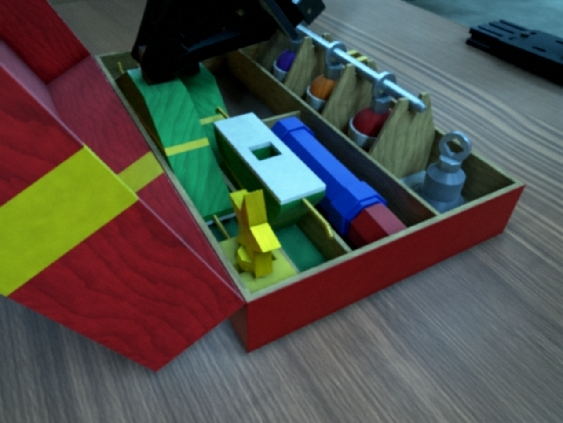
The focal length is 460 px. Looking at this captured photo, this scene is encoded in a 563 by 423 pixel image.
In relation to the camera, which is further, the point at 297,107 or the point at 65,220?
the point at 297,107

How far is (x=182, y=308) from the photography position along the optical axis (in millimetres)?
178

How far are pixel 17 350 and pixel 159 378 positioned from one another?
0.073 meters

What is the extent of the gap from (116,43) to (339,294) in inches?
16.49

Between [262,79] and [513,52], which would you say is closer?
[262,79]

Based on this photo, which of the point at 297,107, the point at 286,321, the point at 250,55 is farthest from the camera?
the point at 250,55

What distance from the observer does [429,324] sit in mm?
243

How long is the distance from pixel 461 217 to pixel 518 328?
6.5 centimetres

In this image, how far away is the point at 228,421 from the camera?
0.201 m

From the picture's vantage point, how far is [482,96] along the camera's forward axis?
0.445 metres

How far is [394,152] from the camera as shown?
30.4 centimetres

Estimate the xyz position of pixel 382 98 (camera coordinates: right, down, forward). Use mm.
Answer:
(68, -76, 308)

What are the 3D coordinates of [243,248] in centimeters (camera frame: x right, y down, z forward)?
(-1.9, 1.8, 22.8)

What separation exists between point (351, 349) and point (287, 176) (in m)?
0.094

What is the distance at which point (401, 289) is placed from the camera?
0.260 meters

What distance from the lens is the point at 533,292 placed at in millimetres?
262

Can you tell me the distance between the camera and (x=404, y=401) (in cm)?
21.1

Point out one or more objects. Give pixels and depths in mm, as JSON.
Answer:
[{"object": "rod", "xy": [387, 87], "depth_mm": 297}, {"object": "small tree tier", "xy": [273, 162], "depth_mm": 250}, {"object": "star", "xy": [250, 256], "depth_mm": 218}]
